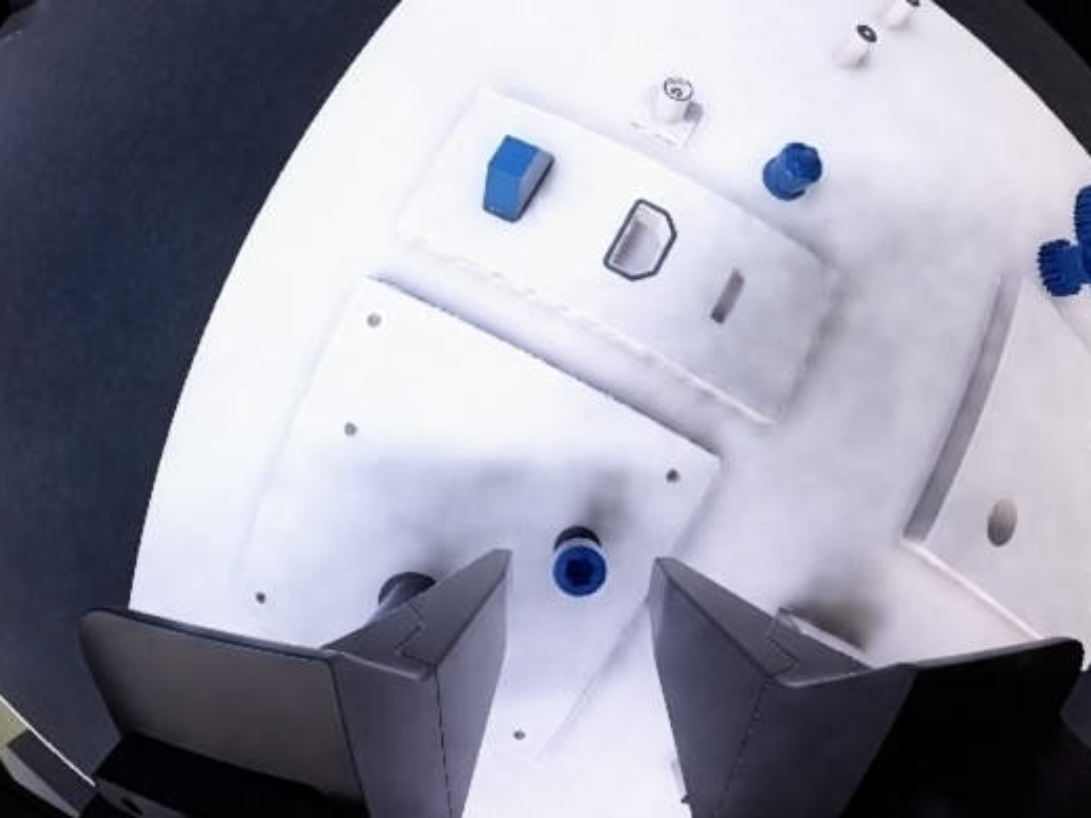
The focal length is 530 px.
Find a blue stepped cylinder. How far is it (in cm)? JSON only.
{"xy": [797, 156], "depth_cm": 12.0}
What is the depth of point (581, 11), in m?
0.126
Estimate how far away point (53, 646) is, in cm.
17.0
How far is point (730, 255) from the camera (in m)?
0.129
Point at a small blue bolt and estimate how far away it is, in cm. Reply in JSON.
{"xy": [581, 556], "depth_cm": 12.2}
